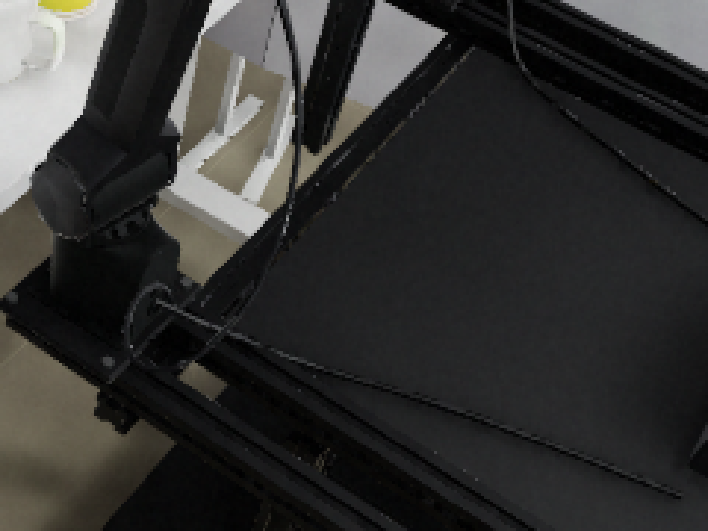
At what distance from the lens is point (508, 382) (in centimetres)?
106.0

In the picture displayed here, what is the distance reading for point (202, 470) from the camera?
1.50 m

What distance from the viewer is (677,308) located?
116.5 centimetres

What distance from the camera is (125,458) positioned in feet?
5.61

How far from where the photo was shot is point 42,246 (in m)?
1.92

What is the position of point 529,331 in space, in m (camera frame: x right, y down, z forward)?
(0.144, 0.056, 1.103)

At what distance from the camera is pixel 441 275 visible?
1122mm

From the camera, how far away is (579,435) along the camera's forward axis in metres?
1.04

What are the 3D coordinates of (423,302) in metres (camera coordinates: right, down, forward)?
(0.057, 0.031, 1.096)

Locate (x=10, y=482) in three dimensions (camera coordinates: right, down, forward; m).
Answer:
(-0.459, 0.293, 1.639)

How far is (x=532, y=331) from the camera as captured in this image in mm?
1104

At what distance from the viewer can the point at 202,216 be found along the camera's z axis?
6.662ft
